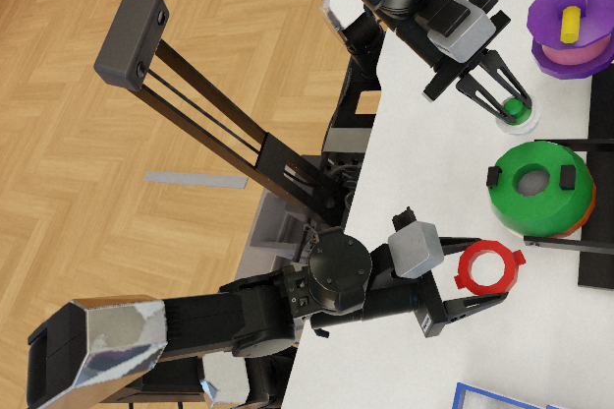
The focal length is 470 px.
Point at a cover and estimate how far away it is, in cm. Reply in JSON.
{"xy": [593, 2], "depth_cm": 52.7}
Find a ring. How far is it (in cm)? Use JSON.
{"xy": [495, 246], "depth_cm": 52.2}
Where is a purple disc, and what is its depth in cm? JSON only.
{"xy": [593, 68], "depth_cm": 56.4}
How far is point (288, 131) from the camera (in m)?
1.89
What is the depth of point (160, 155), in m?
2.19
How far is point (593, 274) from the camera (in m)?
0.57
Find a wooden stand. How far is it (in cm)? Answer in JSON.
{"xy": [542, 209], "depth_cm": 51.2}
